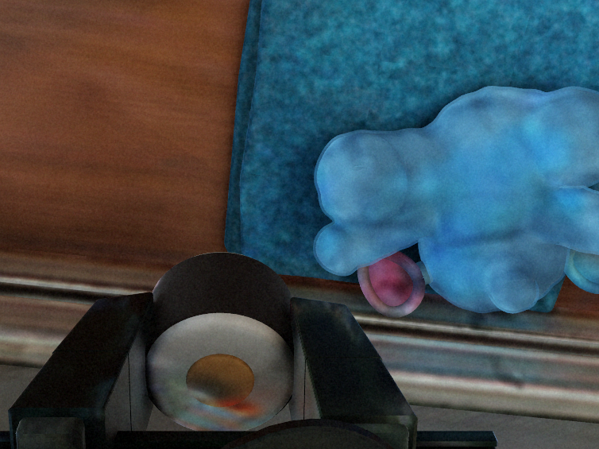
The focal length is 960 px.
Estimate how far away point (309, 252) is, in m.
0.27
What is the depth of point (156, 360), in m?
0.19
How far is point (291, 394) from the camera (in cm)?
19.7
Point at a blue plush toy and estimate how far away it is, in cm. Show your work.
Location: (508, 180)
Edge pixels: (326, 215), (598, 190)
Span in pixels = sqrt((598 - 326)**2 + (215 - 190)**2) = 273 px
True span ~ 6.7 cm
Distance from the camera = focal length * true span / span in pixels = 960 * 6.7 / 273 = 23.6 cm
